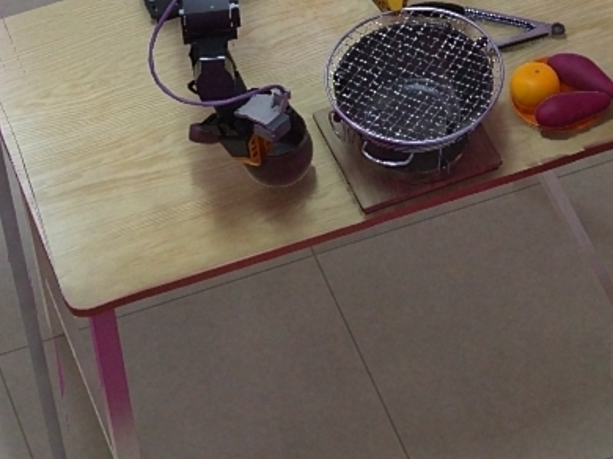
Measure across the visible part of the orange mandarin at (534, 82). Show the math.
Real size ~ 7.6 cm
Opposite edges: (512, 98), (553, 69)
Apparent size = sqrt((553 - 512)**2 + (98 - 69)**2) = 50 px
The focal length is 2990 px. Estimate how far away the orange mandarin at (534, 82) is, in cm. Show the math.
Distance = focal length * real size / apparent size = 2990 * 7.6 / 50 = 454.5 cm
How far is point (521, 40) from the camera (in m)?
4.666
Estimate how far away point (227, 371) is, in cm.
523.2
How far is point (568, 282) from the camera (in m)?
5.319
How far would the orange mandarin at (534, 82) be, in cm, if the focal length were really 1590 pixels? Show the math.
Distance = focal length * real size / apparent size = 1590 * 7.6 / 50 = 241.7 cm
